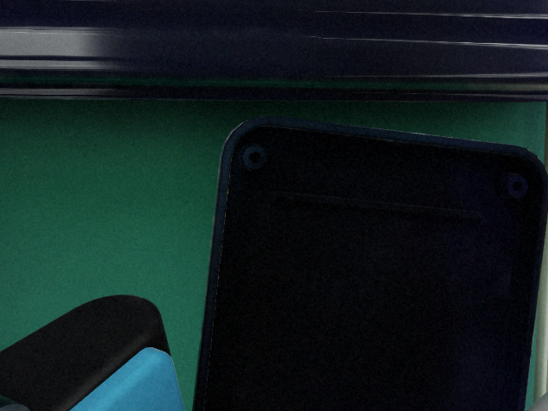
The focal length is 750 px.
> Find out if pixel [324, 366] is farther than 190 millimetres from the camera
No
> What depth does the camera see pixel [388, 293] at? Spell it out.
One hundred twenty-one millimetres
> how much behind pixel [513, 162] is pixel [345, 23]
Spell it out.
Thirty-five millimetres
